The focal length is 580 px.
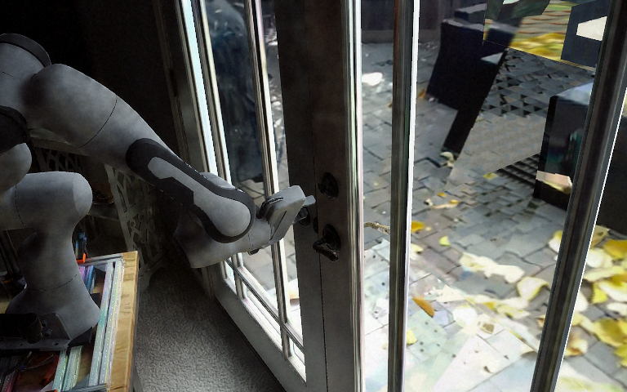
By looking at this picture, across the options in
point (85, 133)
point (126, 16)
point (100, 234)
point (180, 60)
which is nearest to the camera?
point (85, 133)

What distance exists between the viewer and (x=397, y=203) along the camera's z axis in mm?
1072

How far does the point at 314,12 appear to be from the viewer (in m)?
1.095

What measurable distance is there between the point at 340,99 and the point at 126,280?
0.820 m

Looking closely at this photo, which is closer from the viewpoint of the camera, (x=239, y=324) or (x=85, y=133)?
(x=85, y=133)

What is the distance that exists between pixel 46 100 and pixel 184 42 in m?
1.011

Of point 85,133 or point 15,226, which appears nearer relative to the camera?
point 85,133

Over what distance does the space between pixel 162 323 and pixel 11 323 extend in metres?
1.780

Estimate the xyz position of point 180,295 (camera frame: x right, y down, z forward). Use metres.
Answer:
(-0.594, 0.442, 2.564)

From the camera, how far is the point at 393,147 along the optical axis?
102.2cm

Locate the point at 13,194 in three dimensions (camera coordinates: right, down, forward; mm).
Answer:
(-591, -2, 1134)

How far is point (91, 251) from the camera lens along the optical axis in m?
2.745

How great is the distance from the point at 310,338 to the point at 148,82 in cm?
127.4

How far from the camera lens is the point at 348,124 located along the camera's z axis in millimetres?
1131

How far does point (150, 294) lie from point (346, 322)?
4.638 ft

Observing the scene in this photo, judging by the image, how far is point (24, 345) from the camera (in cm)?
128.6

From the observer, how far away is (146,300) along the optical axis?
254.0 centimetres

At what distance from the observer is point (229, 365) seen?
7.231 feet

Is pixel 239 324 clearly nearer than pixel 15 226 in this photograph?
No

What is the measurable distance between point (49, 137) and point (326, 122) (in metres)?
1.547

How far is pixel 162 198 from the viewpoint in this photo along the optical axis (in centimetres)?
279.3

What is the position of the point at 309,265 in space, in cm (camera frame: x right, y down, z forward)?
(-1.2, 18.1, 151.1)

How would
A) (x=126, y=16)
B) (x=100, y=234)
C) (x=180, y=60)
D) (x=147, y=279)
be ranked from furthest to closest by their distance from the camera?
(x=100, y=234) > (x=147, y=279) > (x=126, y=16) > (x=180, y=60)
